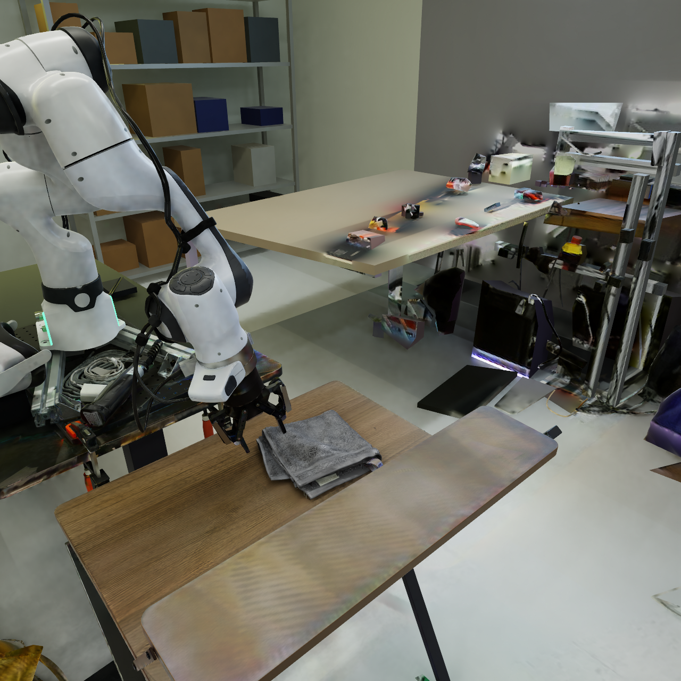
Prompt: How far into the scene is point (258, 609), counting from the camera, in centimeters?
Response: 61.0

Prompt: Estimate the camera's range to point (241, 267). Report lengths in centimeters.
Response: 93.1

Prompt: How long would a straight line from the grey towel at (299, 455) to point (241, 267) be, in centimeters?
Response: 35.2

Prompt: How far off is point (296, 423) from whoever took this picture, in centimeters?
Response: 108.9

